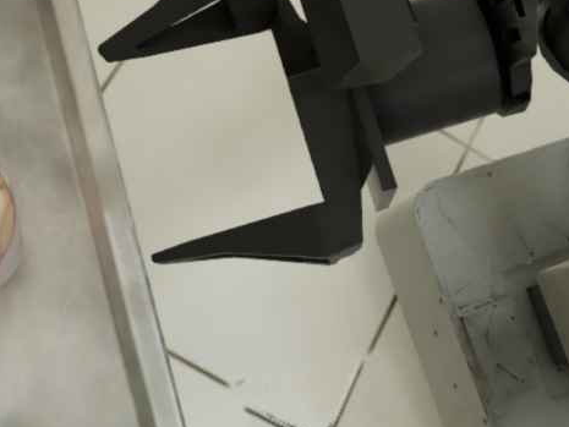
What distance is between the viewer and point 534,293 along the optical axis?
3.532 feet

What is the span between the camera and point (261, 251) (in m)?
0.293

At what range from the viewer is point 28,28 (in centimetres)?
44.7

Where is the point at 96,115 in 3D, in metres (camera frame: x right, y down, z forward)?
(-0.108, -0.057, 0.438)

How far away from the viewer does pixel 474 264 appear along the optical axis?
108.1cm

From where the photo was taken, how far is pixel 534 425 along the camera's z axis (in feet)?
3.469

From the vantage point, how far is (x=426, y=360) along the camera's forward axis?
120.6 centimetres

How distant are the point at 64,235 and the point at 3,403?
0.302 feet

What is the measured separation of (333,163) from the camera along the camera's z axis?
28.8 centimetres

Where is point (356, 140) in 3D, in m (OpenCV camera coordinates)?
(0.028, -0.028, 0.288)

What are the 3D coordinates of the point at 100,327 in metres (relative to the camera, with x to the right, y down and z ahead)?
(-0.100, 0.062, 0.427)

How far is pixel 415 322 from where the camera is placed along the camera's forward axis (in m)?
1.201

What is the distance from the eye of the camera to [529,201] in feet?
3.655
